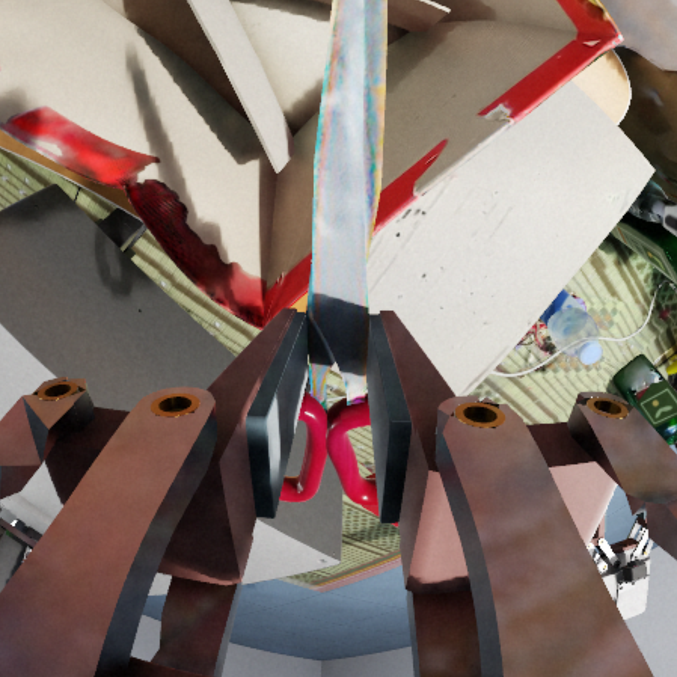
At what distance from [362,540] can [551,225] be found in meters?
1.186

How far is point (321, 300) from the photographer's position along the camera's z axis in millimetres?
101

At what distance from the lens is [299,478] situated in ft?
0.483

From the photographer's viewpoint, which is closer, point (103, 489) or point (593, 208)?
point (103, 489)

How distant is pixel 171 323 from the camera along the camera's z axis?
0.430m

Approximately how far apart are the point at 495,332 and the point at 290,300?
25.7 cm

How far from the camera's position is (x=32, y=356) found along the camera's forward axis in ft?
0.866

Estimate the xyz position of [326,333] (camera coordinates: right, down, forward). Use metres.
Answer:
(-0.003, -0.001, 0.107)

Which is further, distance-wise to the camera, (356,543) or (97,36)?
(356,543)

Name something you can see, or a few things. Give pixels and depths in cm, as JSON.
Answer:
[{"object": "red handled scissors", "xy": [350, 184], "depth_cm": 8.3}]

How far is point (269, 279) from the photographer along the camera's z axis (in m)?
0.201

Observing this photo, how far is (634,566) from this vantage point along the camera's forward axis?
0.316m

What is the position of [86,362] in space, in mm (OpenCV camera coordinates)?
(-227, 24, 308)

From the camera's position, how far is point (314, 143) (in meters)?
0.234

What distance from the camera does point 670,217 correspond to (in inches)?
11.45

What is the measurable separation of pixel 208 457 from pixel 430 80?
213 mm

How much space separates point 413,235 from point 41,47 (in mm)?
310

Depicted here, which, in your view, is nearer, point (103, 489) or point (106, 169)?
point (103, 489)
